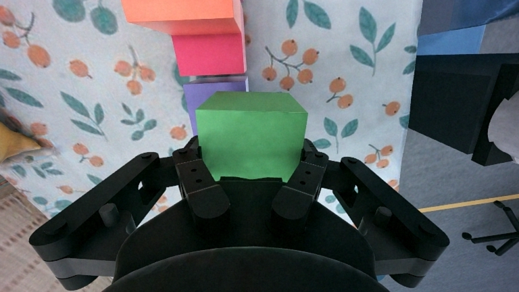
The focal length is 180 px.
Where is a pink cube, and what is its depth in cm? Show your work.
Pixel: (230, 56)
Edges: (172, 41), (244, 37)
Size in the image = √((244 − 172)² + (41 − 37)²) = 72 px
Actual size ≈ 7.4 cm
Distance from the camera = focal length × actual size ÷ size in the image = 180 × 7.4 ÷ 72 = 18.5 cm
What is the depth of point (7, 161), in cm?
31.1
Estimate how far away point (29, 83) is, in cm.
25.9
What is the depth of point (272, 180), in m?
0.090
